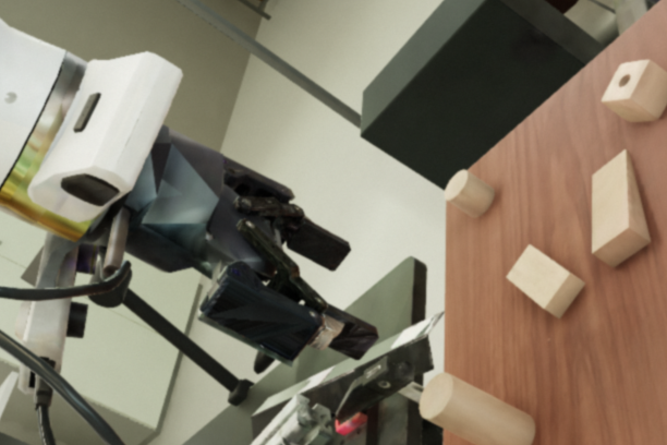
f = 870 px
**Question:** Work out how far the wooden cube at (641, 95) is from the camera's viewpoint. Use mm.
**Answer:** 564 millimeters

**Question:** real length of the tall wooden cylinder at (476, 405)? Use mm.
**Answer:** 72 millimeters

**Question:** What distance is there between the wooden cube at (641, 95) and the long wooden block at (610, 225)? Use mm.
**Answer:** 96 millimeters

**Question:** Tell me the distance from the viewpoint to the wooden block at (553, 281). Use mm.
**Answer:** 562 millimeters

**Question:** What's the minimum gripper opening that fits around the wooden block at (553, 281)? Use mm.
**Answer:** 29 millimeters

**Question:** Work out how far the long wooden block at (610, 225) is from the camera's viewpoint. Use mm.
**Answer:** 535 millimeters

**Question:** How far back from the lens is the tall wooden cylinder at (476, 405)? Use mm.
**Answer:** 522 millimeters

